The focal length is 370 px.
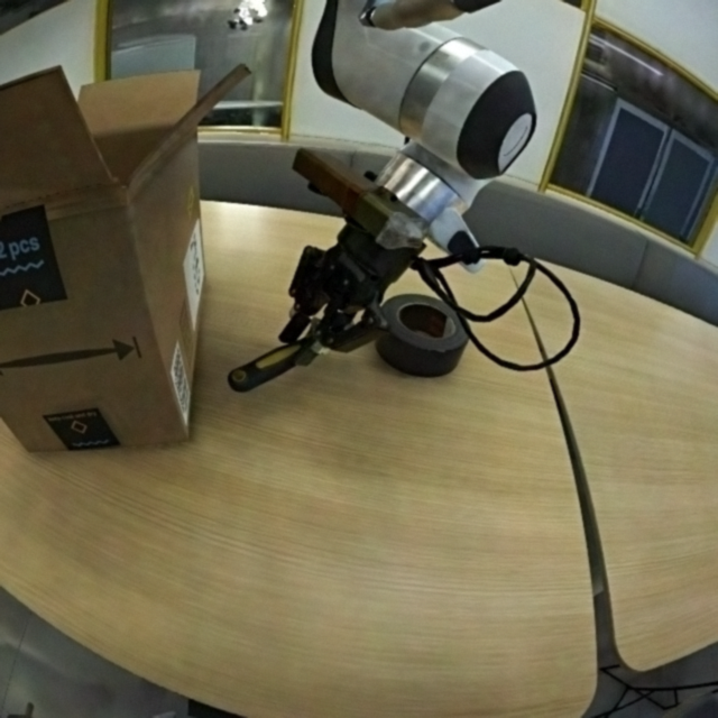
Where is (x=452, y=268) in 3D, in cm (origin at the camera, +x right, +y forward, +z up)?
(19.4, 73.1, 18.7)

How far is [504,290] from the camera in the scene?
2.299ft

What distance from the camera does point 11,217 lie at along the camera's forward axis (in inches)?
5.94

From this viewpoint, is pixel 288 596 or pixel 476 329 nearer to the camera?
pixel 288 596

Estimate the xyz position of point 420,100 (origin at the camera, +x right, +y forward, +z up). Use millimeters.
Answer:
(40, 196, 167)

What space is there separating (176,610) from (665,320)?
47.11 inches

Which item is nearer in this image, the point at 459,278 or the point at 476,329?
the point at 476,329

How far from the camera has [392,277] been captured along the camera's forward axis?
33.4 cm

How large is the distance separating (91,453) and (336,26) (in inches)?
17.81

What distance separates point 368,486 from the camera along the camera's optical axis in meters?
0.349

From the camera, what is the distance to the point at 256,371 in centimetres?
35.9

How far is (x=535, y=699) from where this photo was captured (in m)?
0.194

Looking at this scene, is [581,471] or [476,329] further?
[476,329]

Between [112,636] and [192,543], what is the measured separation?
0.387 ft

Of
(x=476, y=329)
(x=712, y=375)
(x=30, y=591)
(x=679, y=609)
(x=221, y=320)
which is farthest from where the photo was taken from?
(x=712, y=375)

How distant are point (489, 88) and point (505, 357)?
423mm

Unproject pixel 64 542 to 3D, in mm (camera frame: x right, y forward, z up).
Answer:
(-276, 237, -172)

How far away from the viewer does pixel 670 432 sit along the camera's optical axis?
18.04 inches

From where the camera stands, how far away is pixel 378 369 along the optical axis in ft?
1.558

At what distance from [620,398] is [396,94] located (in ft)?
1.848

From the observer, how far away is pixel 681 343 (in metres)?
0.701

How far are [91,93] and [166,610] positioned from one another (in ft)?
2.143

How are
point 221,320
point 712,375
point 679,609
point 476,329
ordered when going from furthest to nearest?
point 712,375 > point 476,329 > point 221,320 > point 679,609
